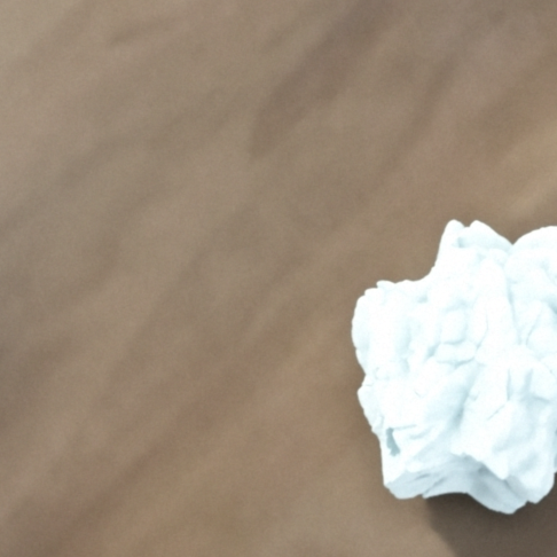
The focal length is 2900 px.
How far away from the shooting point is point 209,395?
808 mm

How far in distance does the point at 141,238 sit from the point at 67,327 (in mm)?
33

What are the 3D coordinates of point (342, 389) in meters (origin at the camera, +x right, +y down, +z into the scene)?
(0.018, 0.031, 0.806)

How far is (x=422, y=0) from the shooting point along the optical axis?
82.8 cm

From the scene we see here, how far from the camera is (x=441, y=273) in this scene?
0.749 meters

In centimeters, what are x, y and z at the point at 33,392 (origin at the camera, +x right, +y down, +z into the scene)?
(-6.8, 3.2, 81.1)

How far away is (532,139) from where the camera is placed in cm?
81.8

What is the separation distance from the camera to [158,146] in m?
0.824

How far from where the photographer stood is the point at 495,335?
73.7 centimetres

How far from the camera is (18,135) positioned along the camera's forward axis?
82.7 centimetres

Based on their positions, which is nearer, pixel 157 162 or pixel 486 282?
pixel 486 282

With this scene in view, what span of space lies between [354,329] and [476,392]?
0.132 feet

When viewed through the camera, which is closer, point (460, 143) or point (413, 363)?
point (413, 363)

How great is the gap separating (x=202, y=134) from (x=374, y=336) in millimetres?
100

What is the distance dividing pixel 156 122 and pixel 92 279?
49 millimetres

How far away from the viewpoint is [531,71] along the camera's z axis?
822mm

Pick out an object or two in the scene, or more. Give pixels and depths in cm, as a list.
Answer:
- crumpled paper (523, 343): 73.9 cm
